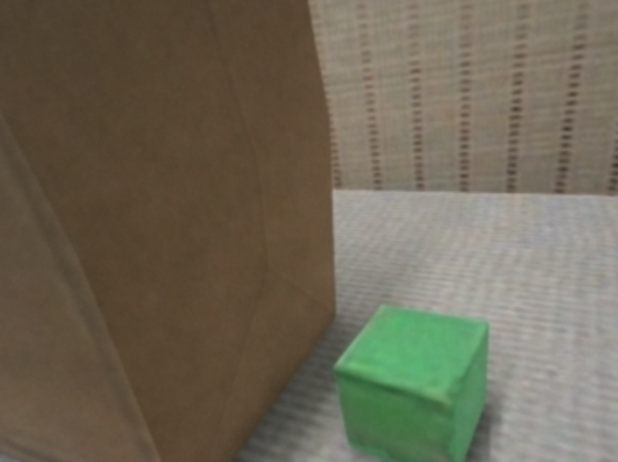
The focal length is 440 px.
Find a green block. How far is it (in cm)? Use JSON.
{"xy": [428, 430], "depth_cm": 17.6}
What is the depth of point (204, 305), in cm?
16.8
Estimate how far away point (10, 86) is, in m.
0.10
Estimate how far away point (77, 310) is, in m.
0.13
